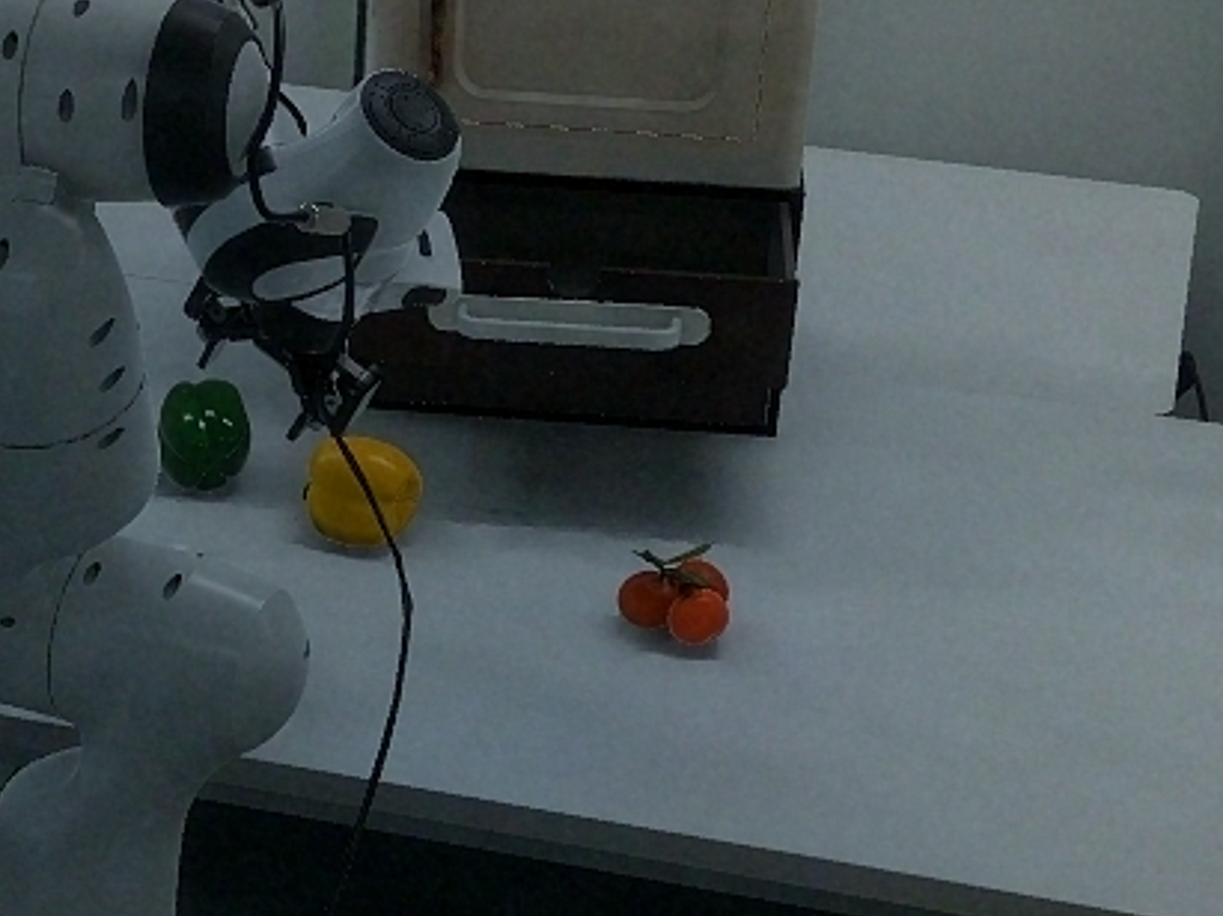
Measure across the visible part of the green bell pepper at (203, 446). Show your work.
Real size ≈ 8.7 cm
Edge pixels: (203, 380), (203, 490)
Apparent size = 490 - 380 = 110 px
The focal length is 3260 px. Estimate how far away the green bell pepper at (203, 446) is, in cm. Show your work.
Distance from the camera = focal length * real size / apparent size = 3260 * 8.7 / 110 = 257.8 cm
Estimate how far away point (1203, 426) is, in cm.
266.9
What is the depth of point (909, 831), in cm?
209.4
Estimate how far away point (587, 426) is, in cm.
264.8
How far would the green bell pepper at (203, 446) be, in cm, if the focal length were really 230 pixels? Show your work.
Distance from the camera = focal length * real size / apparent size = 230 * 8.7 / 110 = 18.2 cm
